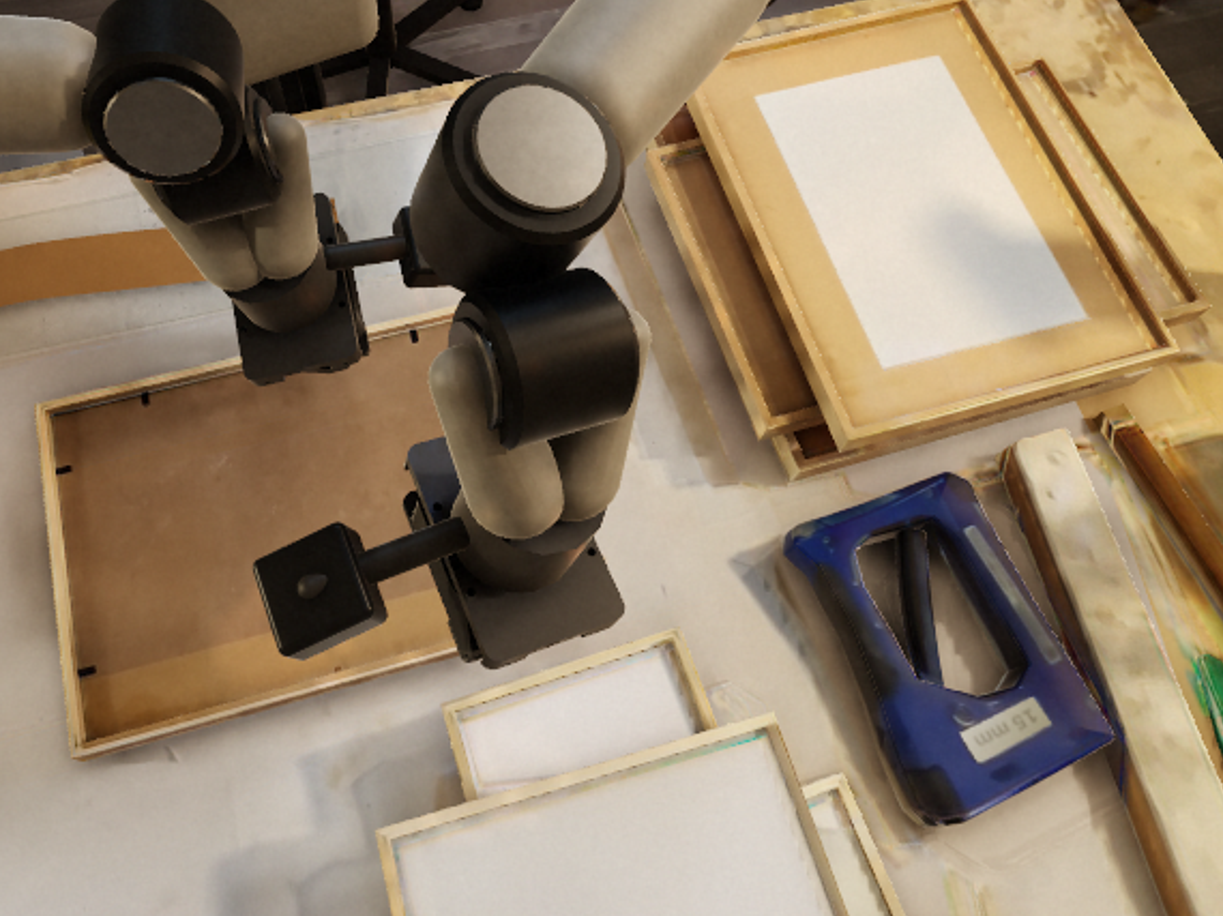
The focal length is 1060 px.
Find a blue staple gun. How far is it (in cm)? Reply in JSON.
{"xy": [927, 766], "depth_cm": 59.0}
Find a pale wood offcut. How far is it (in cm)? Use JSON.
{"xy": [1127, 657], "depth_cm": 61.5}
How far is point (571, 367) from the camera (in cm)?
35.7
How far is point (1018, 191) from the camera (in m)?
0.720
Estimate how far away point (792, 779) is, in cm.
54.7
